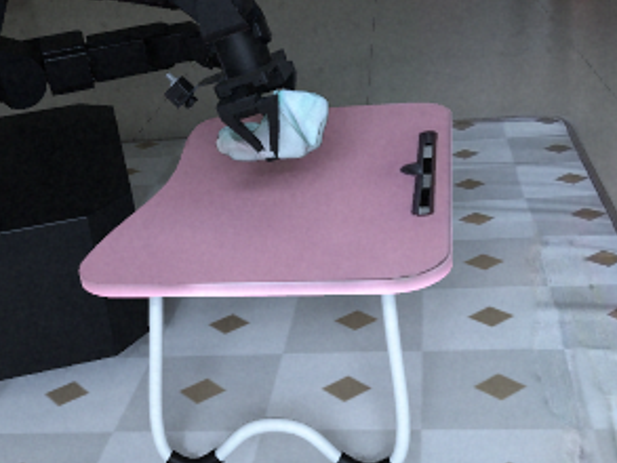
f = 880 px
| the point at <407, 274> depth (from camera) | 0.85 metres |
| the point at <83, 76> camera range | 1.54 metres |
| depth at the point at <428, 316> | 1.28 metres |
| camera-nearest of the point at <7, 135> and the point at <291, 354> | The point at <291, 354> |
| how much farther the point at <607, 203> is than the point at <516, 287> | 0.24 metres |
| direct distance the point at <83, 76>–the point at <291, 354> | 0.66 metres |
